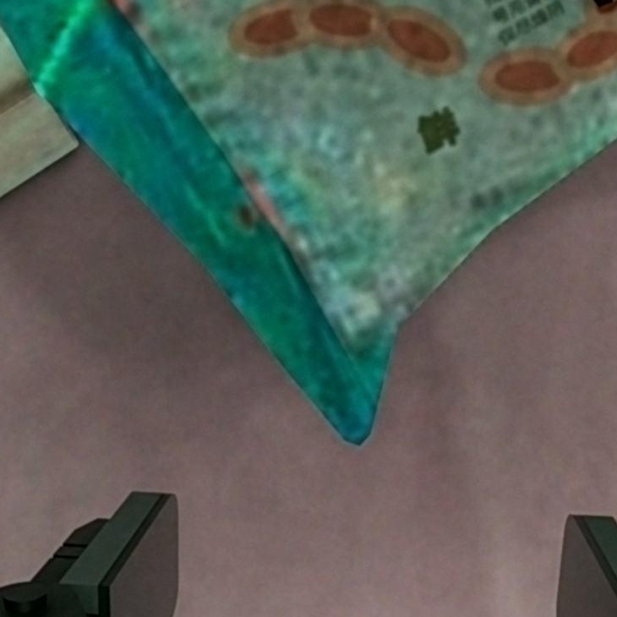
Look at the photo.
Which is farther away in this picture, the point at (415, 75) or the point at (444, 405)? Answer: The point at (444, 405).
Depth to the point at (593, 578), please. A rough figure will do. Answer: Roughly 5 in.
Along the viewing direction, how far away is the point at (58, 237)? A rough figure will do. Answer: Roughly 12 in.
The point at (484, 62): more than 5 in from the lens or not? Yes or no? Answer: Yes.
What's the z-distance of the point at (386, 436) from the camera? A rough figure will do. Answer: Roughly 11 in.
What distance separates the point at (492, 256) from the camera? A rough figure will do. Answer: Roughly 12 in.
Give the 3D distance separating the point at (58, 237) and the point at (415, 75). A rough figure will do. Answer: Roughly 6 in.
